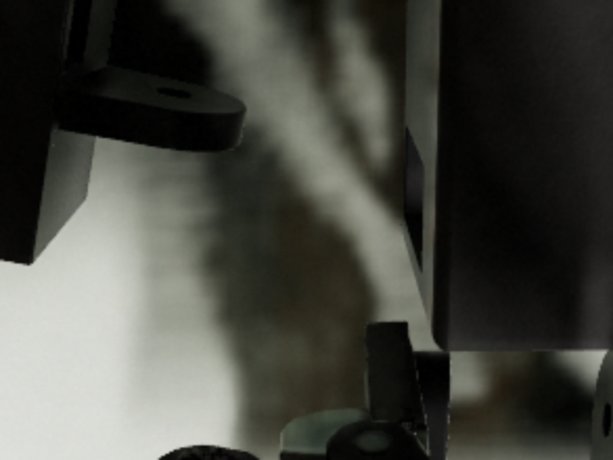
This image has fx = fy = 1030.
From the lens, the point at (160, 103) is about 154 mm away.
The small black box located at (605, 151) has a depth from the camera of 134 mm.
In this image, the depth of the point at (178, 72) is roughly 178 mm.
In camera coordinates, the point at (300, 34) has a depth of 176 mm.
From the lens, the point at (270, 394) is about 196 mm away.
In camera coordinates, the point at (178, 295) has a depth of 190 mm.
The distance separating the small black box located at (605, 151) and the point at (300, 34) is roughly 63 mm.
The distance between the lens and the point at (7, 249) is 150 mm.
